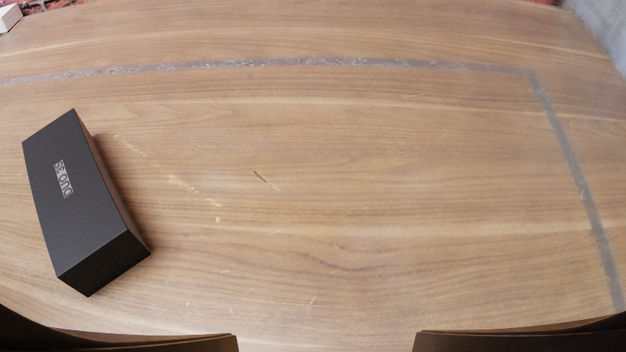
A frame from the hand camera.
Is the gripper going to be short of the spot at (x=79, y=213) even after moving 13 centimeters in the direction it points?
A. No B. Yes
B.
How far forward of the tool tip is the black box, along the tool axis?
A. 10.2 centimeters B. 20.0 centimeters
B.
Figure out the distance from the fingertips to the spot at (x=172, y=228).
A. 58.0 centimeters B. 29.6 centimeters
B.
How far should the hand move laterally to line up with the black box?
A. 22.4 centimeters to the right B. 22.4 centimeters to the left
B.
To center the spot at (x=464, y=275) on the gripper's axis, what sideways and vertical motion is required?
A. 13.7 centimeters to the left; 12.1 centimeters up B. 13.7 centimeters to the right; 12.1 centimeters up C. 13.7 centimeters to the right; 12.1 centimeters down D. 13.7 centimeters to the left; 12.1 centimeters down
C.
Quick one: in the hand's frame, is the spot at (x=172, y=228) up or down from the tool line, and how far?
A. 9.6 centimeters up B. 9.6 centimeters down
B.
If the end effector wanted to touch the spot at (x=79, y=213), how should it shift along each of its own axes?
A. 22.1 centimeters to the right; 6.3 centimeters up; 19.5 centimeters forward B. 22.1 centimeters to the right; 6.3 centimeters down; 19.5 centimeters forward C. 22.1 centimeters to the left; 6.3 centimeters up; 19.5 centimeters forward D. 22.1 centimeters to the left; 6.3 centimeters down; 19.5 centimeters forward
D.
